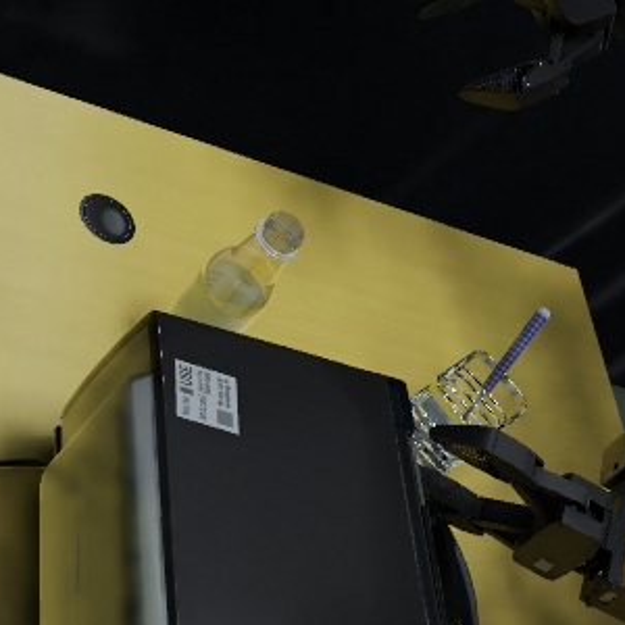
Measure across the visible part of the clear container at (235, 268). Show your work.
True size ~ 6.0 cm
Edge pixels: (216, 252), (270, 297)
Size in pixels = sqrt((270 - 216)**2 + (297 - 252)**2) = 70 px
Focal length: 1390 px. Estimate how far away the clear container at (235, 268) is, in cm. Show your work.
Depth = focal length * true size / size in pixels = 1390 * 6.0 / 70 = 119.1 cm
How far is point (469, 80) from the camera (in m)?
2.066
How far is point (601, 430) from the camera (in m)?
1.572
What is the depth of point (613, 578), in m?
1.162
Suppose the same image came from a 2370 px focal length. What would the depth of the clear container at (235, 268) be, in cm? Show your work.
Depth = focal length * true size / size in pixels = 2370 * 6.0 / 70 = 203.1 cm
